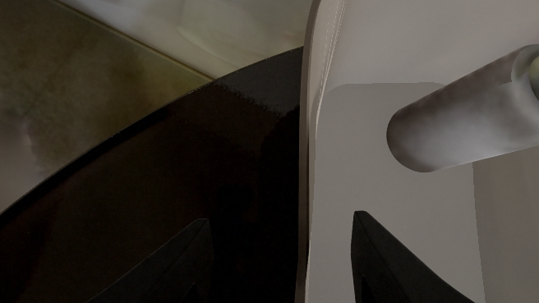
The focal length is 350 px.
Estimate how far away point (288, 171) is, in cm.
21.8
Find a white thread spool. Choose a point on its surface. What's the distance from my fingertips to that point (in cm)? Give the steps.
Where the fingertips would meet: pixel (281, 235), depth ≈ 8.7 cm
White thread spool: pixel (466, 129), depth ≈ 15.3 cm
Ahead = object depth − fingertip depth = 15.3 − 8.7 = 6.6 cm
Right of the fingertips ≈ 7.9 cm
Down from the fingertips ≈ -2.6 cm
Total distance = √(ahead² + right² + down²) = √(6.6² + 7.9² + (-2.6)²) = 10.6 cm
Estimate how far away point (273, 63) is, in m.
0.231
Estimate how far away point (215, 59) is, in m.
0.871
